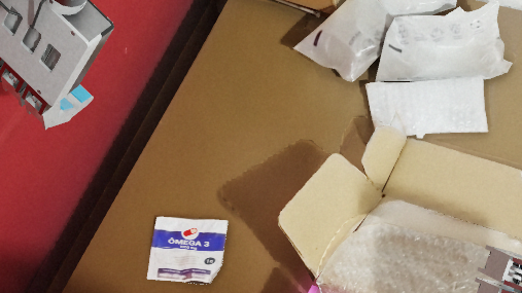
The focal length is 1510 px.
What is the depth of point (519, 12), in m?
1.94
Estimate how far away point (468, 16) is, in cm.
182.7
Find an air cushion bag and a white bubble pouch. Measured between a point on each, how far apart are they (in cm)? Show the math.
Air cushion bag: pixel (415, 38), depth: about 184.6 cm
White bubble pouch: pixel (439, 106), depth: about 185.5 cm
Gap in the image plane: about 8.8 cm
Depth gap = 185.5 - 184.6 = 0.9 cm
Distance = sqrt(gap in the image plane^2 + depth gap^2) = sqrt(8.8^2 + 0.9^2) = 8.8 cm
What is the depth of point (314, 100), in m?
1.91
